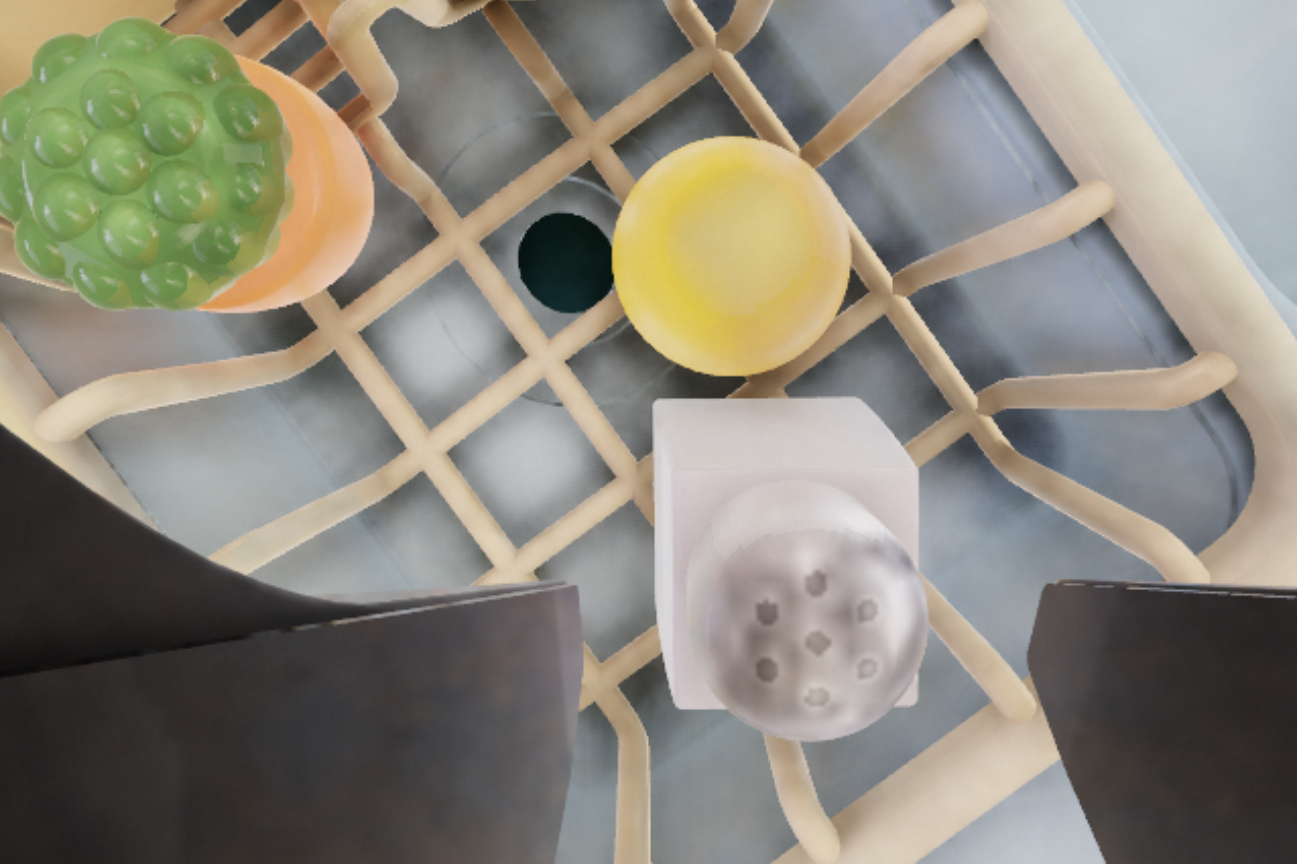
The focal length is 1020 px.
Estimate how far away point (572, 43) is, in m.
0.18
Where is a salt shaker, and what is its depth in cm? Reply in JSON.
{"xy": [757, 572], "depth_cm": 9.8}
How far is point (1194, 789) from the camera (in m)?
0.07
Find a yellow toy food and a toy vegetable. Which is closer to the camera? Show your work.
Yellow toy food: at (712, 263), depth ≈ 13.2 cm
Toy vegetable: at (88, 165), depth ≈ 10.9 cm
Depths: 10.9 < 13.2
Closer: toy vegetable
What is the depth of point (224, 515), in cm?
14.2
